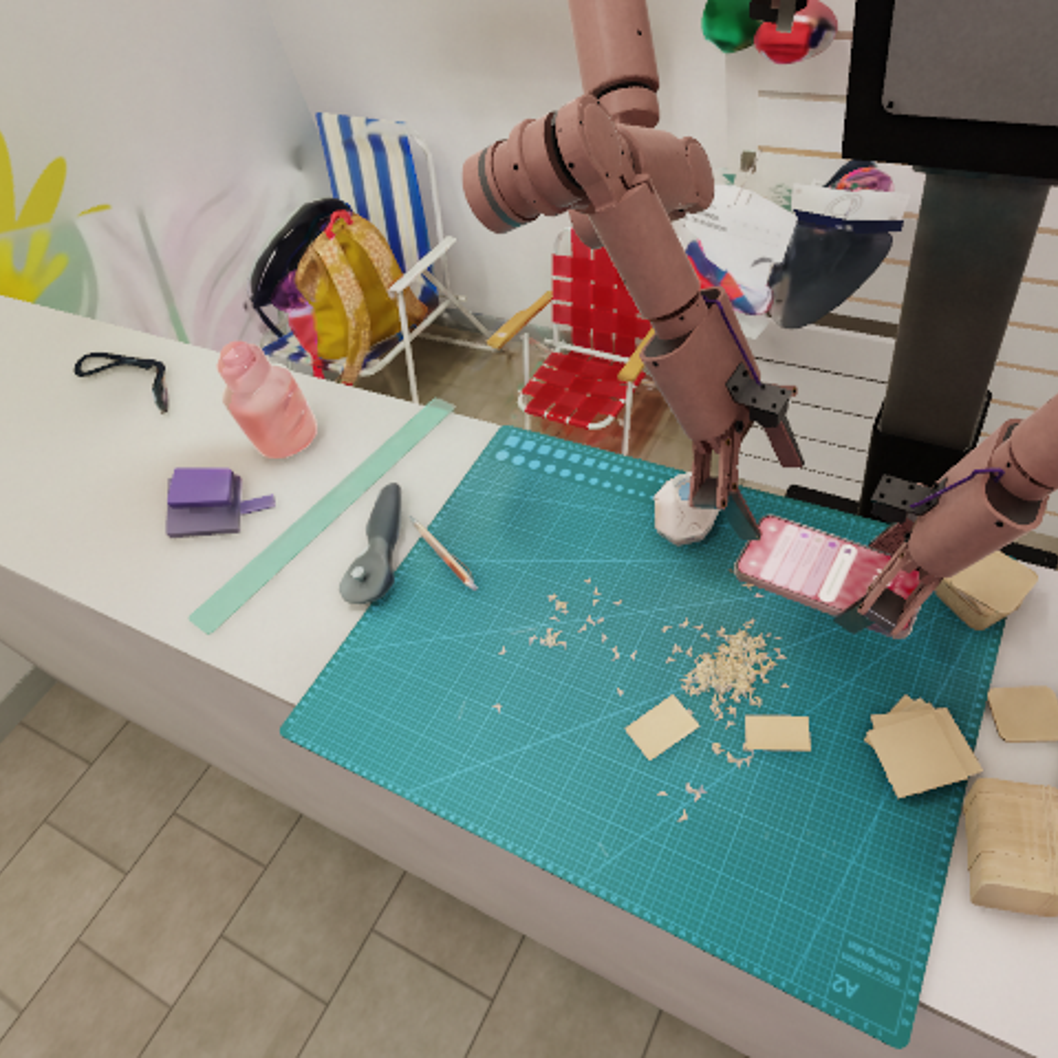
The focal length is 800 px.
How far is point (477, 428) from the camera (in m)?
1.03
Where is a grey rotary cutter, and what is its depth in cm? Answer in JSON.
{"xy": [375, 583], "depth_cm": 87.1}
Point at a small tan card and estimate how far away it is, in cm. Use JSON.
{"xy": [768, 730], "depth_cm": 71.8}
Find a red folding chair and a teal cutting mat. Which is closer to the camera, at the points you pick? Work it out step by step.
Red folding chair: pixel (611, 325), depth ≈ 233.9 cm
Teal cutting mat: pixel (858, 865), depth ≈ 64.1 cm
Depths: 64.1 < 233.9
Answer: teal cutting mat
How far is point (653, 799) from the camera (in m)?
0.70
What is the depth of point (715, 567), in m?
0.84
